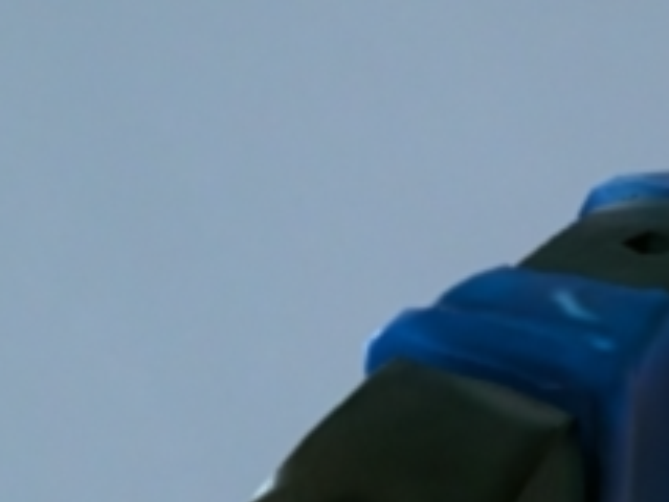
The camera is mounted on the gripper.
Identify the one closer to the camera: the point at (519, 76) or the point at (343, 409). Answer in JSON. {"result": "point at (343, 409)"}
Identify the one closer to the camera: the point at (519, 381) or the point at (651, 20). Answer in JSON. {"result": "point at (519, 381)"}
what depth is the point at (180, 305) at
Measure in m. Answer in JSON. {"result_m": 1.098}
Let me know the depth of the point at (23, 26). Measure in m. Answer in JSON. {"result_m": 1.172}
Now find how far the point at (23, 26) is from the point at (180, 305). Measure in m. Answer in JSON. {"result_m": 0.172}
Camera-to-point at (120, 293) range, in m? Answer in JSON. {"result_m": 1.103}
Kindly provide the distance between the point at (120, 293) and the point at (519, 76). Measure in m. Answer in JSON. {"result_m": 0.215}
